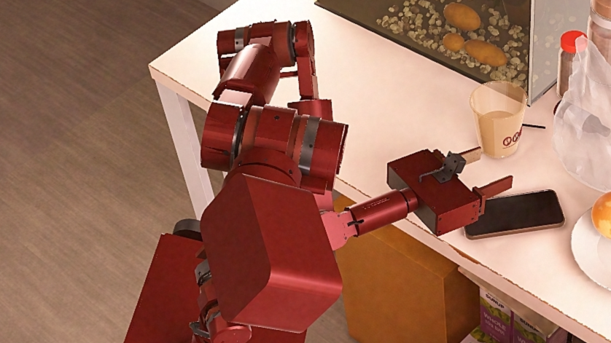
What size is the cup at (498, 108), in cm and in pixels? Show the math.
True size ≈ 12.6 cm
Edges: (498, 81), (498, 158)
Size in pixels = 158 - 81 = 77 px
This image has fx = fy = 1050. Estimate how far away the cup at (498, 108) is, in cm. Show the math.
Distance = focal length · true size / size in pixels = 1050 · 12.6 / 77 = 171.8 cm
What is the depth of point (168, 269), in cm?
102.3
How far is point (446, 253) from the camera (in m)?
1.641
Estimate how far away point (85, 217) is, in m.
2.954
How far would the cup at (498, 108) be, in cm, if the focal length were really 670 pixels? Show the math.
Distance = focal length · true size / size in pixels = 670 · 12.6 / 77 = 109.6 cm
